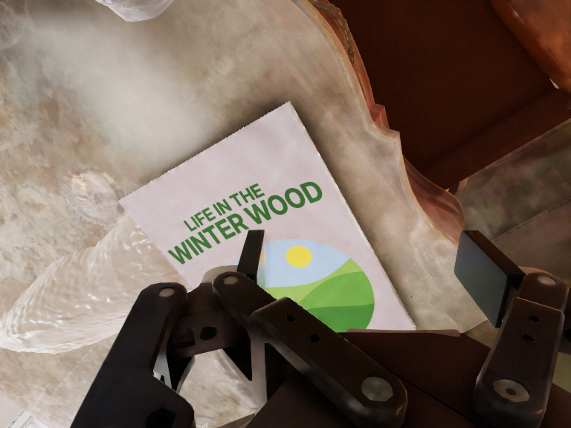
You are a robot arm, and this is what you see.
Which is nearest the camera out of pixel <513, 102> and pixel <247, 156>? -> pixel <247, 156>
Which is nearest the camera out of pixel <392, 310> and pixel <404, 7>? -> pixel <392, 310>
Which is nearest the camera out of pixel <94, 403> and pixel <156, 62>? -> pixel <94, 403>
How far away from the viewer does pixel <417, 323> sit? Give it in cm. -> 32.4
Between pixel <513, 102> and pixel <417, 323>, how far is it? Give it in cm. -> 28.4
